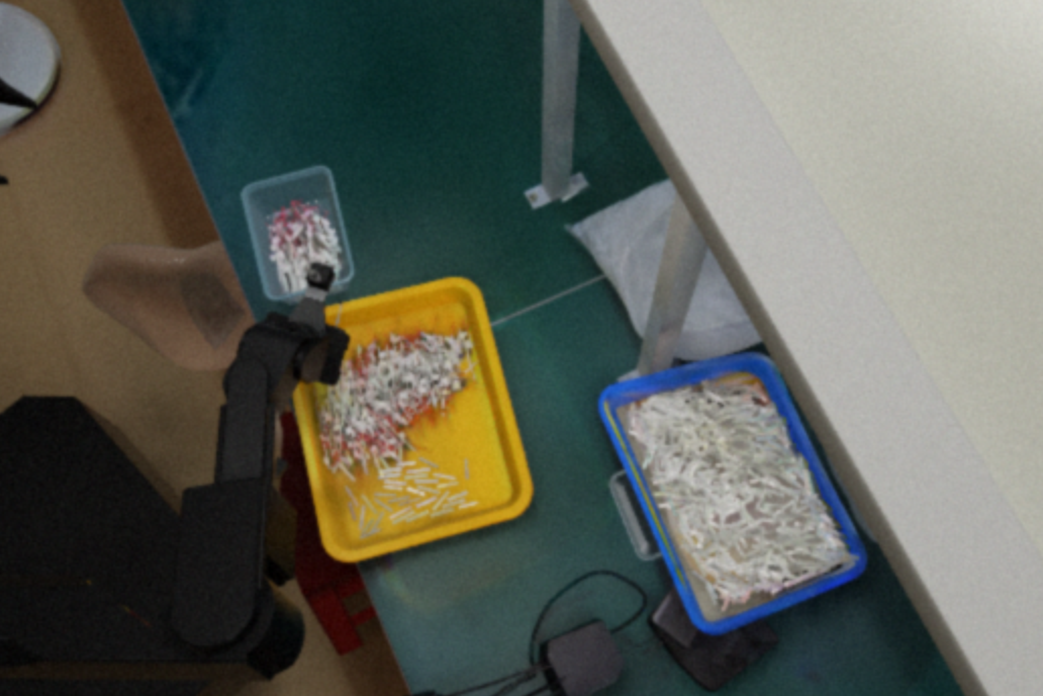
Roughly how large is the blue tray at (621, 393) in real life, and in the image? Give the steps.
Real size ≈ 32.6 cm
Opposite edges: (681, 366), (787, 606)
Size in pixels = sqrt((787 - 681)^2 + (606 - 366)^2) = 262 px
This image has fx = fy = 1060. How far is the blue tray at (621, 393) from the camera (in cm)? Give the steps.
Distance from the camera = focal length * real size / size in pixels = 1060 * 32.6 / 262 = 131.9 cm
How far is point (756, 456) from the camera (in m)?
1.34
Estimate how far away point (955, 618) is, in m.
0.48
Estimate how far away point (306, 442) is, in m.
1.32
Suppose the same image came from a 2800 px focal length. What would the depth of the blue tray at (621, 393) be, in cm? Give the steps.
Distance from the camera = focal length * real size / size in pixels = 2800 * 32.6 / 262 = 348.4 cm
